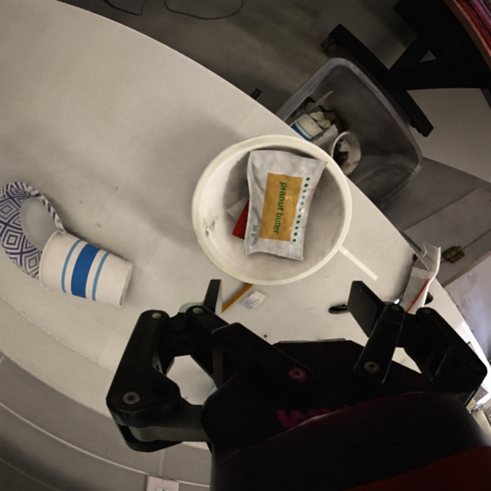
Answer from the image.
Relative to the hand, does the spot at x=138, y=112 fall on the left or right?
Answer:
left
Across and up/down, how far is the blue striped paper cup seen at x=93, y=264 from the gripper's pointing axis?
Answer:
left 21.3 cm and down 2.3 cm
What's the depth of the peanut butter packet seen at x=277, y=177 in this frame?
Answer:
about 21.9 cm
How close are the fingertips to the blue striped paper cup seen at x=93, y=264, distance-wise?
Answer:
about 23.6 cm
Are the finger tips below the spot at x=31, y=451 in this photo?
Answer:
no
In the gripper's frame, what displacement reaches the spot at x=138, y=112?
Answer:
left 14.6 cm, up 15.2 cm and forward 11.7 cm
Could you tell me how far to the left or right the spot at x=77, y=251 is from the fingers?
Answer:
left 23.5 cm
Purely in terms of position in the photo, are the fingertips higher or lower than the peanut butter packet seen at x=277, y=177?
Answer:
lower
